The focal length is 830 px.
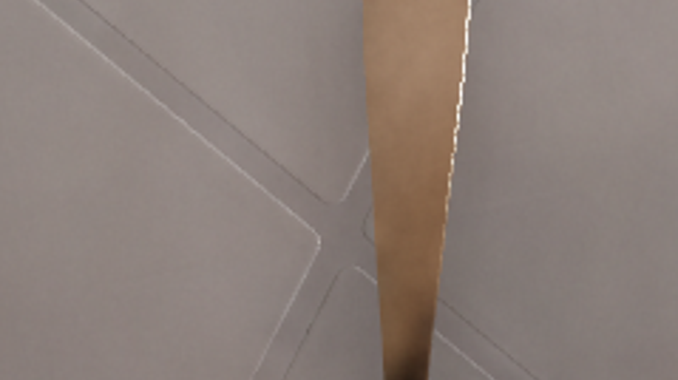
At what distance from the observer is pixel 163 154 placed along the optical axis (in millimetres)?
199

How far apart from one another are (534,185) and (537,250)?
0.61 inches

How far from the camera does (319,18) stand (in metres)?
0.20

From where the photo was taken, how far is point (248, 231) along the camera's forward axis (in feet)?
0.65

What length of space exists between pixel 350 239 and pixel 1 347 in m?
0.08

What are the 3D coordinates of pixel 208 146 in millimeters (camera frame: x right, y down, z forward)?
(-30, -10, 198)

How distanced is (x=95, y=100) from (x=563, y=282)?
117mm

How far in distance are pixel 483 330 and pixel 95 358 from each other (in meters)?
0.09

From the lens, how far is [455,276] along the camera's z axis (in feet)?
0.63

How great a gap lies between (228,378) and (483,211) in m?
0.07

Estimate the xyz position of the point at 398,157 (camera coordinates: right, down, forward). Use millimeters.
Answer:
(10, -5, 135)

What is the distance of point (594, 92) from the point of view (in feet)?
0.62

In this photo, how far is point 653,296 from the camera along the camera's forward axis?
0.617 ft

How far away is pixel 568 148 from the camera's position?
0.19 metres

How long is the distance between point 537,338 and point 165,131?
0.10m

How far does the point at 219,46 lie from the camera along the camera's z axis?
19.8 cm

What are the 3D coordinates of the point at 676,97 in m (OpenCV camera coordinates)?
(0.080, -0.022, 0.188)

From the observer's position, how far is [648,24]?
188 millimetres
